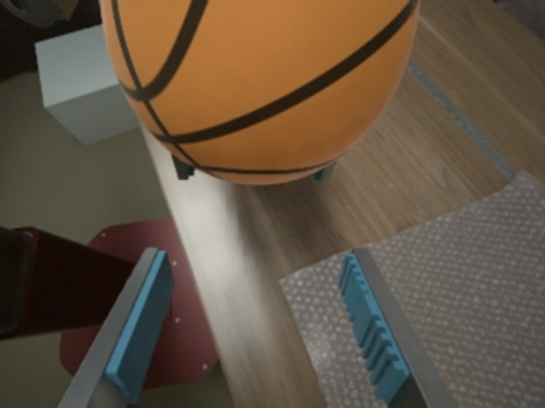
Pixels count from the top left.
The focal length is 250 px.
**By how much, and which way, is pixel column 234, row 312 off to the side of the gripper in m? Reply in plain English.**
Something like 0.024 m to the left.

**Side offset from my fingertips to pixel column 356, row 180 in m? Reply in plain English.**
0.148 m to the right, more or less.

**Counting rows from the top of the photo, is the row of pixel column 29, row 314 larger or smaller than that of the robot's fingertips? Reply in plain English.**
The row number is larger for pixel column 29, row 314.

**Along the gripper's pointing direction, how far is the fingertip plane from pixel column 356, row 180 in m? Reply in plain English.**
About 0.248 m.

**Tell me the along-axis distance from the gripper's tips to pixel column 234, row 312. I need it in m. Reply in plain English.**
Around 0.103 m forward.

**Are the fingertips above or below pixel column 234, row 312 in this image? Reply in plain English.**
The fingertips appear above pixel column 234, row 312 in the image.

